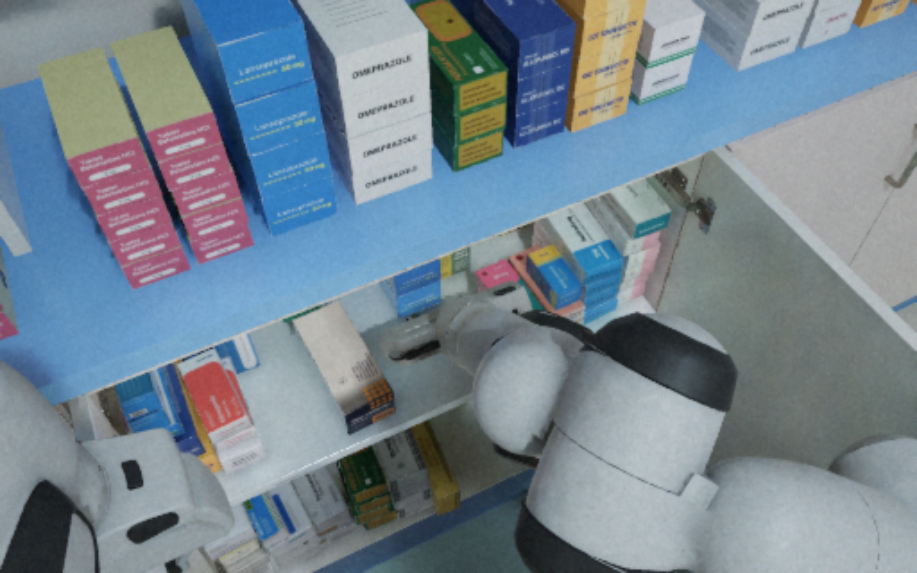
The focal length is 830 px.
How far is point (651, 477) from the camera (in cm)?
56.1
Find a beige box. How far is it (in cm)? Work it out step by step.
Pixel: (368, 385)
Edge pixels: (315, 309), (375, 422)
Size in the image = √((375 - 315)² + (422 - 309)²) = 128 px
True size ≈ 19.5 cm
Depth = focal length × true size / size in the image = 830 × 19.5 / 128 = 126.4 cm
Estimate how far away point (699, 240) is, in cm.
113.9
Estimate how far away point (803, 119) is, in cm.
107.1
